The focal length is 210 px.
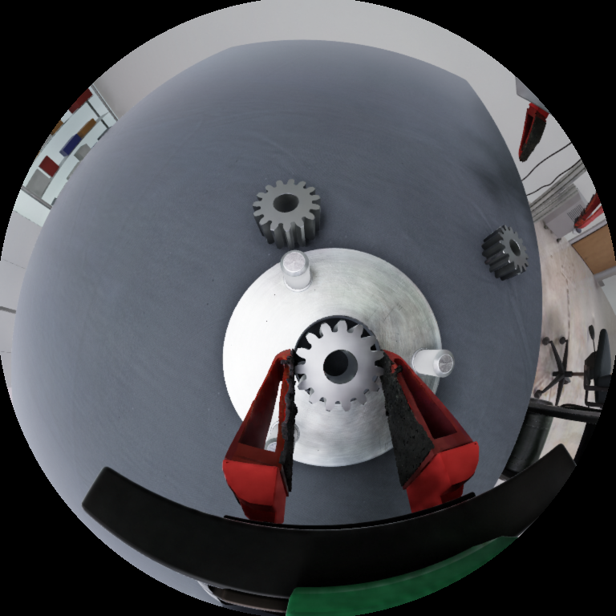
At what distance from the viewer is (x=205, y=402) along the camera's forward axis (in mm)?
122

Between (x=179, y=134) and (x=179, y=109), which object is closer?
(x=179, y=134)

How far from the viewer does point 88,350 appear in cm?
13.1

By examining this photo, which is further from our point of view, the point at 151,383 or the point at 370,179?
the point at 370,179

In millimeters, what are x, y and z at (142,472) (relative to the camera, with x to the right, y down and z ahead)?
(-147, 145, 109)

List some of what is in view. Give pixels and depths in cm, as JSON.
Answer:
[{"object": "swivel chair", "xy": [546, 340], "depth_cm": 89.2}, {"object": "grey gear", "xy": [349, 346], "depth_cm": 9.3}]

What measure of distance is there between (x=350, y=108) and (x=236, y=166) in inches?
6.48

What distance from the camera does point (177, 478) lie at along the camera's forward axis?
109mm

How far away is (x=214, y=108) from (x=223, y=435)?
385 millimetres

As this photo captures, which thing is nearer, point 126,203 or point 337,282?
point 337,282

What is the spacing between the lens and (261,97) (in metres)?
0.191

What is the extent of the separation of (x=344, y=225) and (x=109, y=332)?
0.720 ft

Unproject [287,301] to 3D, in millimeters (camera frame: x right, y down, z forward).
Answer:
(-12, -4, 125)

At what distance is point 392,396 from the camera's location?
2.93 inches

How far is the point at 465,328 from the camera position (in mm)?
126

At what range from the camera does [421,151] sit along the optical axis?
0.161 m

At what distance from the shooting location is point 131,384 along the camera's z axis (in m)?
0.125

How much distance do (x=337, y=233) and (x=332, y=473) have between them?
164 mm
